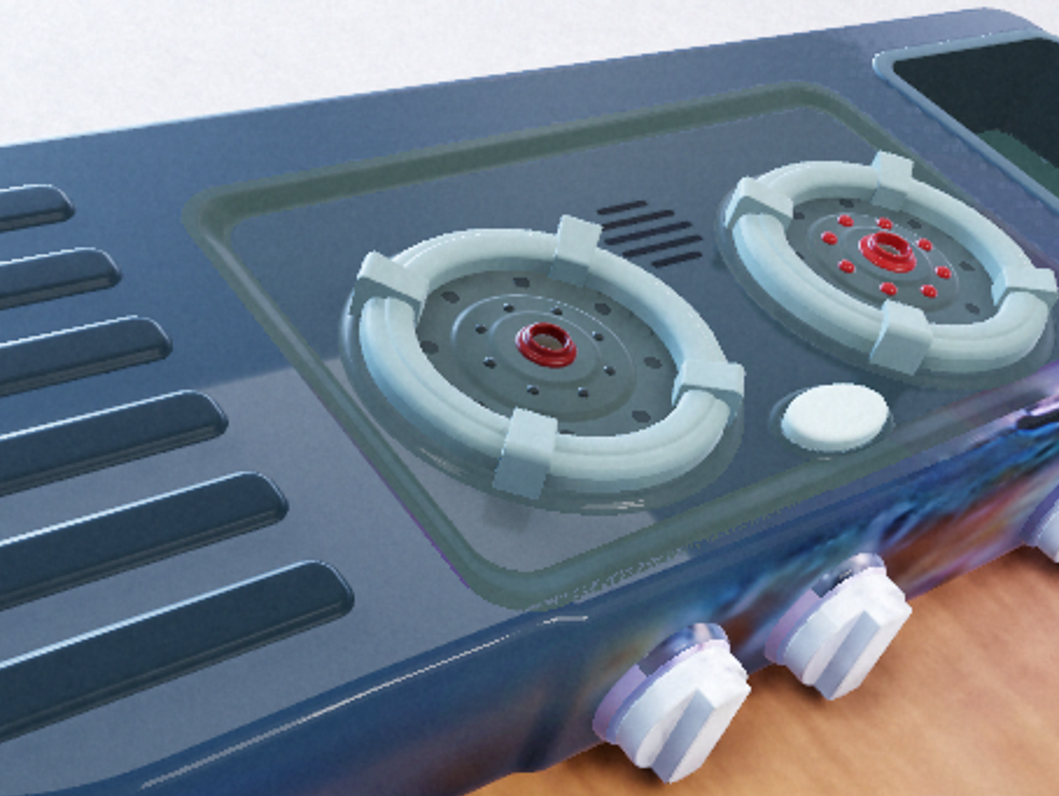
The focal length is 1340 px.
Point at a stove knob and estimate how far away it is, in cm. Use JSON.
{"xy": [868, 629], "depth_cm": 27.8}
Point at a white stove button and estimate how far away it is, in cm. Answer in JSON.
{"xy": [852, 423], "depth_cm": 29.5}
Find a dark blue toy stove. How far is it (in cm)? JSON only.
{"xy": [183, 419], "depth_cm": 25.2}
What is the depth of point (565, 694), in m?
0.249
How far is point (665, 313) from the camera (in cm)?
30.3
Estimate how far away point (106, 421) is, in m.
0.247
